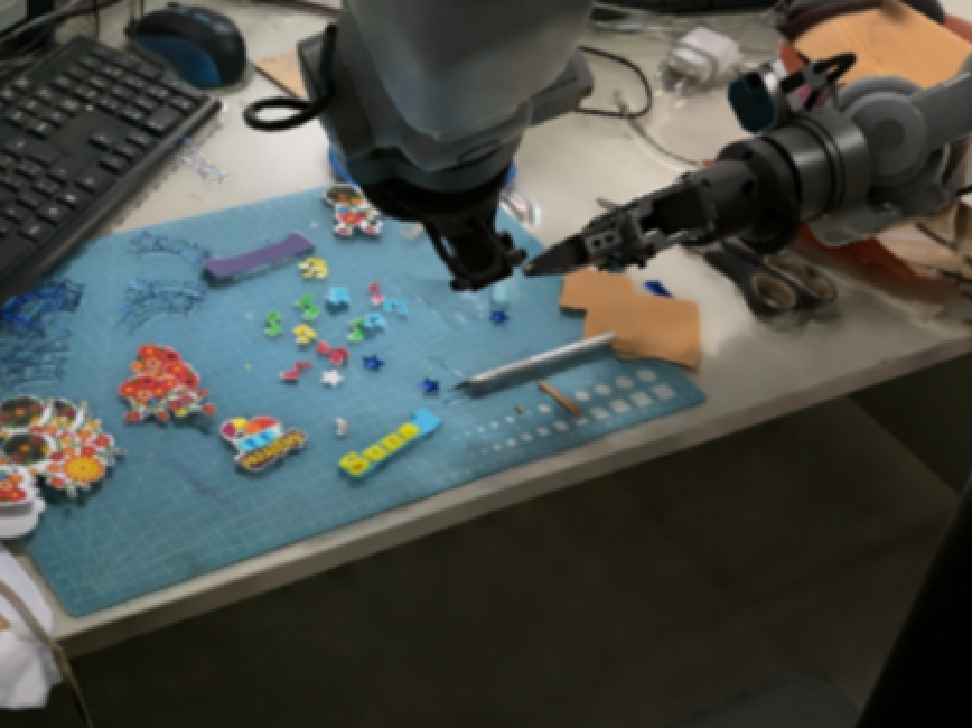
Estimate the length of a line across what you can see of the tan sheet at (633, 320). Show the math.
True span: about 9.9 cm
Opposite edges: (557, 304), (700, 335)
Apparent span = sqrt((700 - 557)^2 + (335 - 304)^2) = 146 px
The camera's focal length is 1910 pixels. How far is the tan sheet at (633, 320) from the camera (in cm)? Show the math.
Distance = focal length * true span / apparent span = 1910 * 9.9 / 146 = 129.5 cm
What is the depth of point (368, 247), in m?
1.308
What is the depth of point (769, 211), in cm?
125.6
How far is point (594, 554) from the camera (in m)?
2.198
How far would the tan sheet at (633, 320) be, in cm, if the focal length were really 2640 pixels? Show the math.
Distance = focal length * true span / apparent span = 2640 * 9.9 / 146 = 179.0 cm
